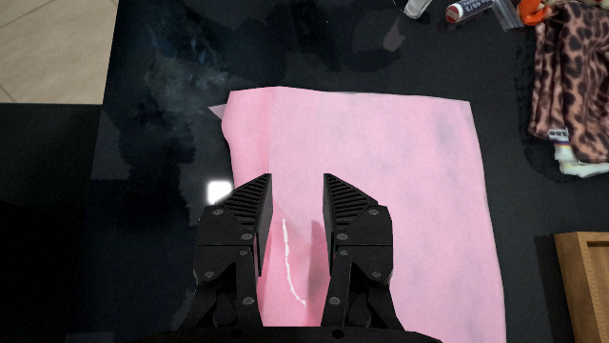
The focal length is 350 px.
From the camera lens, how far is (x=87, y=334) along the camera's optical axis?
0.250 m

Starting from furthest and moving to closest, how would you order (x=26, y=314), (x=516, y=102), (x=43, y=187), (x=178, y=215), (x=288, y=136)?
(x=43, y=187)
(x=26, y=314)
(x=516, y=102)
(x=288, y=136)
(x=178, y=215)

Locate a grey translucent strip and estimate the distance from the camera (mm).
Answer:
(512, 17), 403 mm

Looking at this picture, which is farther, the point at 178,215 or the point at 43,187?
the point at 43,187

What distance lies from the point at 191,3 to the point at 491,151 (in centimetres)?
33.6

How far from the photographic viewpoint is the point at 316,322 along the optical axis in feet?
0.866

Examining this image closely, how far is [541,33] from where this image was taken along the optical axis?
407 millimetres

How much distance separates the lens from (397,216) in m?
0.316

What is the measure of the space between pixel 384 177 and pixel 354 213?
166 millimetres

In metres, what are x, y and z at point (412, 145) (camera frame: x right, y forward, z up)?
(0.106, 0.341, 0.026)

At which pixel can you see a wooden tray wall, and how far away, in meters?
(593, 334), 0.303 meters

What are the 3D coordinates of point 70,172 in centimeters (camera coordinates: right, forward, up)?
(-42.6, 63.4, -0.3)

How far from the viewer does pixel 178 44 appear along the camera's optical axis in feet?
1.068

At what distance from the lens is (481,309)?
30.9cm

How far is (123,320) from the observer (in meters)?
0.256

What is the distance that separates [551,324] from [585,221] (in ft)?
0.376

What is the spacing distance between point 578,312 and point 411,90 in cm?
25.6

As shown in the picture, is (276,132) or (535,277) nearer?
(276,132)

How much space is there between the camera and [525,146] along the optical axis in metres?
0.368
